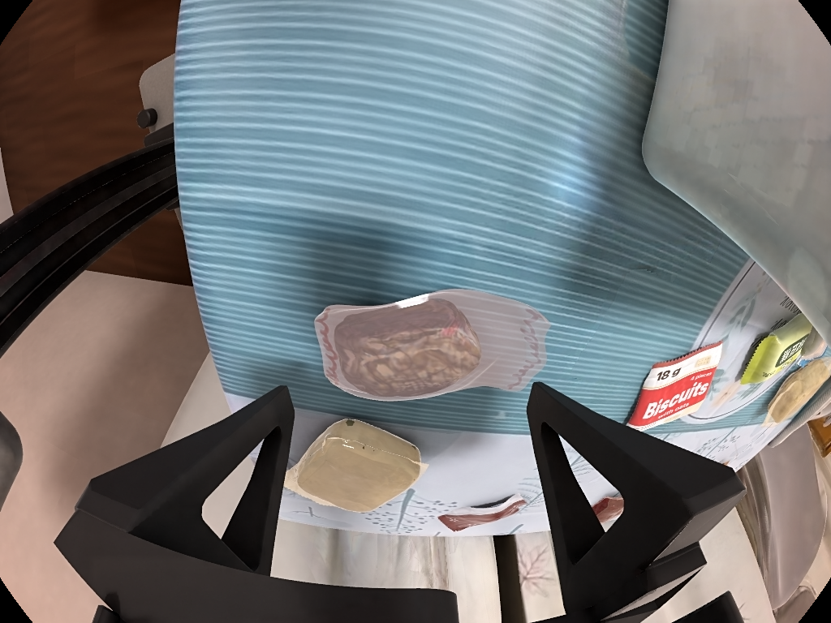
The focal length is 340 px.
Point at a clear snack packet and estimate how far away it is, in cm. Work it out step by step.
Position in the image: (397, 337)
Edges: (321, 353), (545, 335)
Size in the image = sqrt((545 - 321)^2 + (353 - 335)^2) = 225 px
Real size ≈ 8.9 cm
Depth = focal length * real size / size in the image = 340 * 8.9 / 225 = 13.4 cm
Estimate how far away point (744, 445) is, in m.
0.270
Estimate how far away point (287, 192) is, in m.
0.106
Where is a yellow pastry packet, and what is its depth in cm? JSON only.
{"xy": [345, 482], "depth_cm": 17.5}
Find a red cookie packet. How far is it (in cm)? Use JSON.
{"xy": [687, 381], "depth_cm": 16.3}
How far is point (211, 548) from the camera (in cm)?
5.3
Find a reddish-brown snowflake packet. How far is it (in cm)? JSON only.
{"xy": [467, 516], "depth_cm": 27.2}
